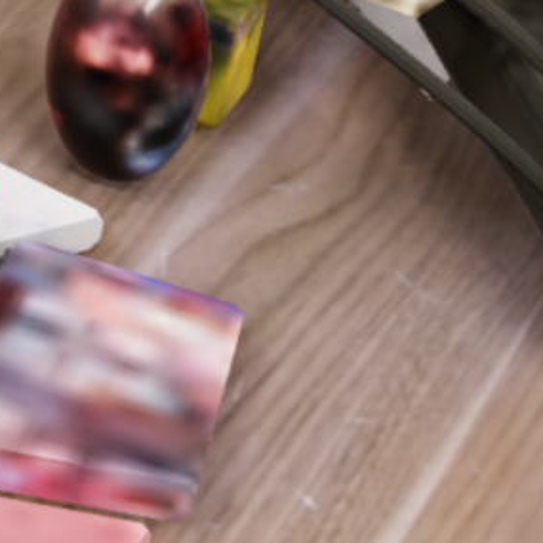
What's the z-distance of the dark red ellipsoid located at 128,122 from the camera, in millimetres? 675 mm
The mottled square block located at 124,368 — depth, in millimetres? 609 mm
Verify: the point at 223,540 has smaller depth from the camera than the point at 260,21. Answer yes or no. Yes
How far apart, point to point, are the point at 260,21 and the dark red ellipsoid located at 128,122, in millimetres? 81 mm
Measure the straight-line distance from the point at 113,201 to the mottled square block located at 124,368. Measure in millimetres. 98 mm
